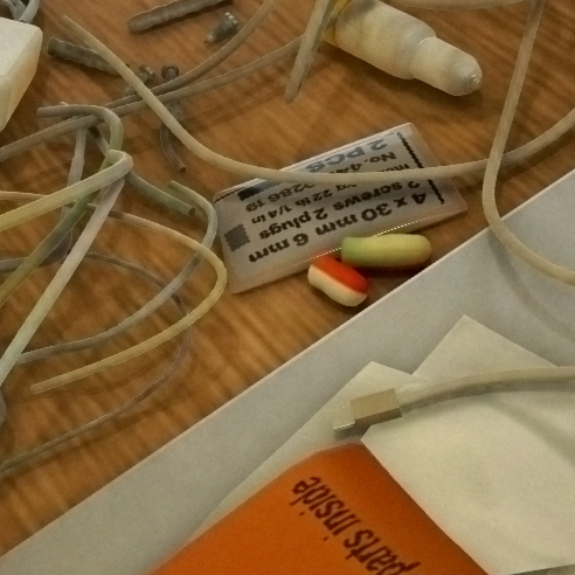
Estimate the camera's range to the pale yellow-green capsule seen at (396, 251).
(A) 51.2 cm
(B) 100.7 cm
A
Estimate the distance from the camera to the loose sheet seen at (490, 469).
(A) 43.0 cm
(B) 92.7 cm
A
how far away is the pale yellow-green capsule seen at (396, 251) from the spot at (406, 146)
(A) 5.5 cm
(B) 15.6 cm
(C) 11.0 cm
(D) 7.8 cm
A
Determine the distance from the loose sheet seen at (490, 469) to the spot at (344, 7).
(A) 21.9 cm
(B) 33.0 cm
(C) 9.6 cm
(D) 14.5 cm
A
